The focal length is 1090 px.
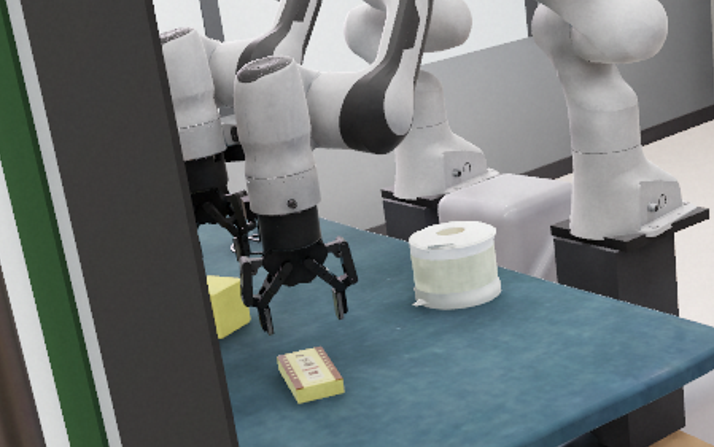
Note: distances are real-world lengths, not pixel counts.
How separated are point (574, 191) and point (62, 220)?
130.0 cm

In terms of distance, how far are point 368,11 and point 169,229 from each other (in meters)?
1.590

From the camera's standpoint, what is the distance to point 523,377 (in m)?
1.329

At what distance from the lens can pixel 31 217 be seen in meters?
0.607

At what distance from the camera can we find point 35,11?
0.559m

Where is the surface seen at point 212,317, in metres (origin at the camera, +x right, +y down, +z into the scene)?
(-0.080, 0.052, 0.603)

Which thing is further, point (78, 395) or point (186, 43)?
point (186, 43)

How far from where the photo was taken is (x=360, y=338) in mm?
1530

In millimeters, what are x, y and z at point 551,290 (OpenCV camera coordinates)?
(287, 99, 1604)

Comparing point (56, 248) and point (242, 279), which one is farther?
point (242, 279)

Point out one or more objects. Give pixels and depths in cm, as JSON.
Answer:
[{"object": "white roll", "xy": [461, 253], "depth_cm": 156.5}]

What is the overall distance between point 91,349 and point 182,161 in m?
0.133

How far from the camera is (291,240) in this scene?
4.326 ft

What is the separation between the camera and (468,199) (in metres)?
2.044

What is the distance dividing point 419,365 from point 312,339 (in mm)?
201

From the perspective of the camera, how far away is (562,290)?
1.597m

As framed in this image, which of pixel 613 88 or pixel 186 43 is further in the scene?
pixel 613 88

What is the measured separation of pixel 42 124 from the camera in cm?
59.6
